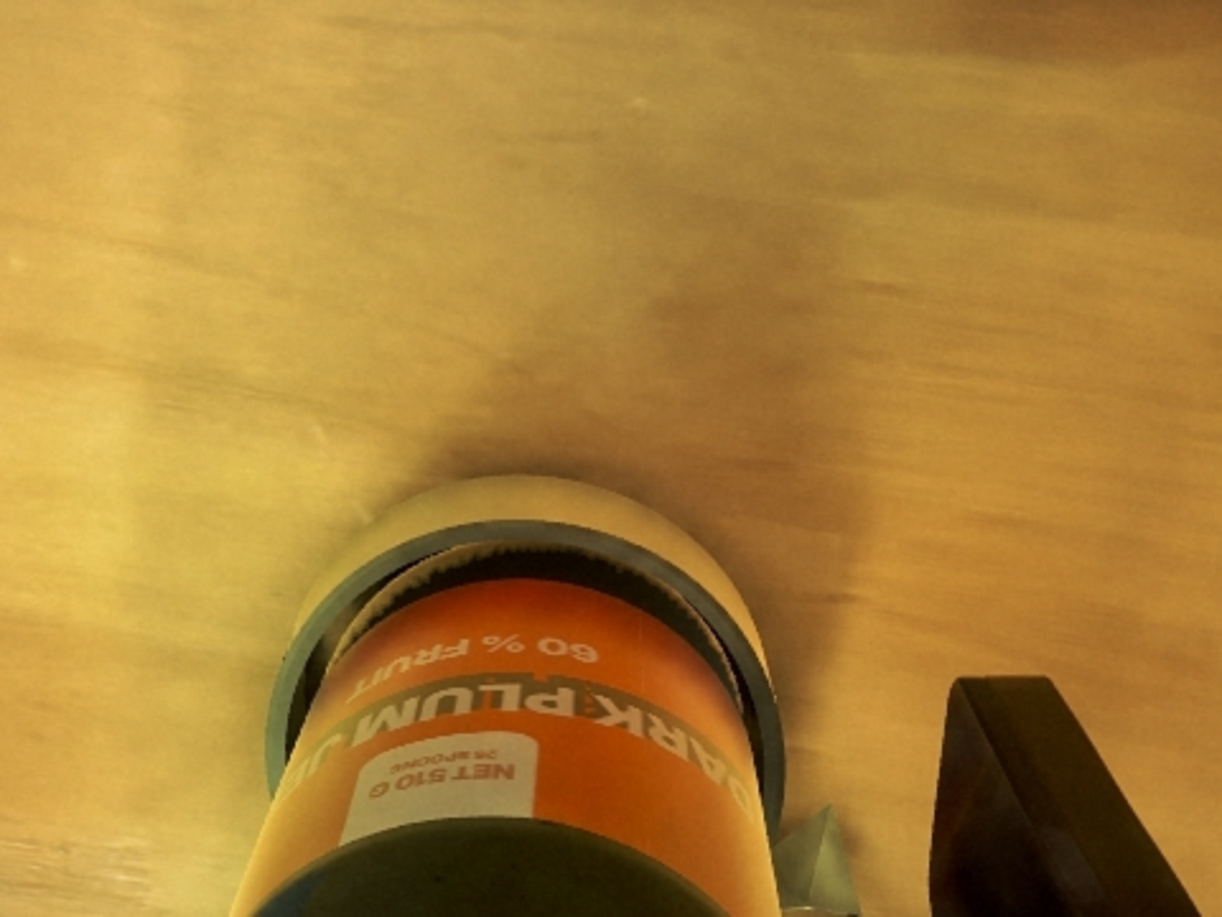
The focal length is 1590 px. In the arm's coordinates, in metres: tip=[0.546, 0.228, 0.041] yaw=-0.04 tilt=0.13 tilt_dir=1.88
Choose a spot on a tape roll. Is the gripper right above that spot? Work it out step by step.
Tape roll: pixel (406, 536)
Going straight down, the gripper lands at: (491, 331)
Error right in the picture ≈ -0.012 m
Error up in the picture ≈ -0.027 m
Picture right, in the arm's axes = (cos(yaw), sin(yaw)) = (cos(-0.04), sin(-0.04)) = (0.999, -0.040)
Picture up, in the arm's axes = (-sin(yaw), cos(yaw)) = (0.040, 0.999)
Move = error right × picture right + error up × picture up = -0.012 × (0.999, -0.040) + (-0.027) × (0.040, 0.999) = (-0.013, -0.026) m
New position = tip + move = (0.546, 0.228) + (-0.013, -0.026) = (0.533, 0.202) m
Distance to move = √((-0.013)² + (-0.026)²) = 0.029 m
Lined up (within 0.02 m)? 0.029 ≥ 0.02, so no
